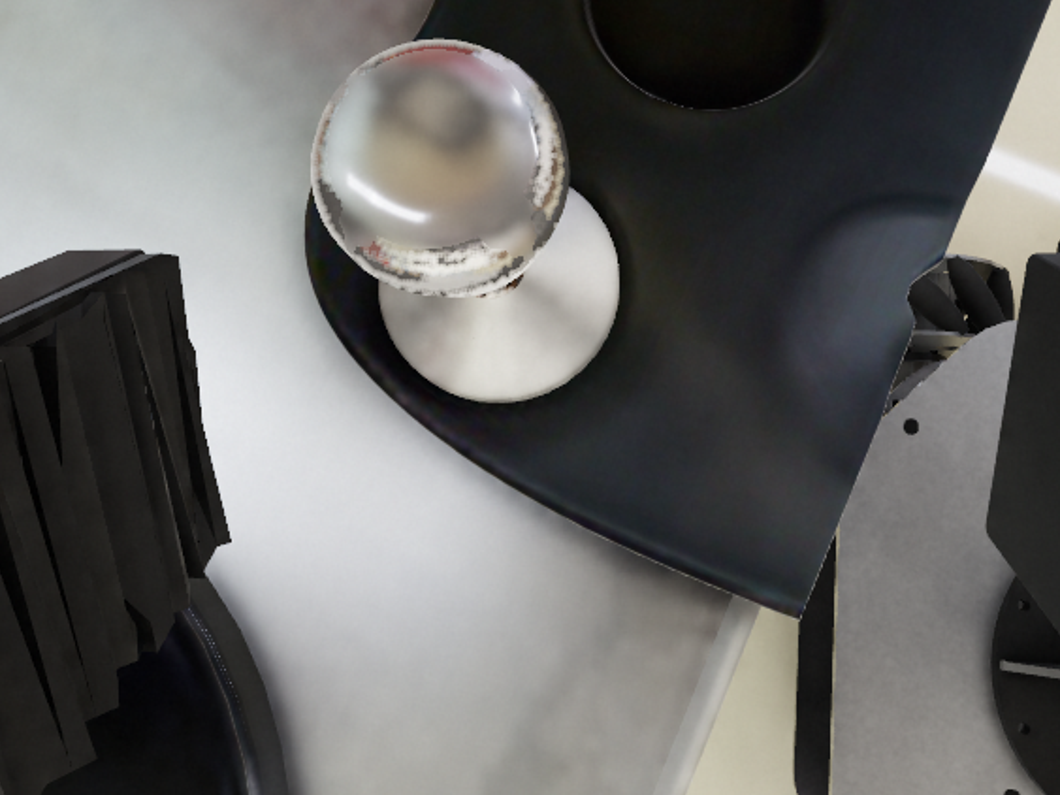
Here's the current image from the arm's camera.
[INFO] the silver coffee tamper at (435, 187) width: 3.7cm
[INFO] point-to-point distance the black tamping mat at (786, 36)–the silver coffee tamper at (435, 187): 13.2cm
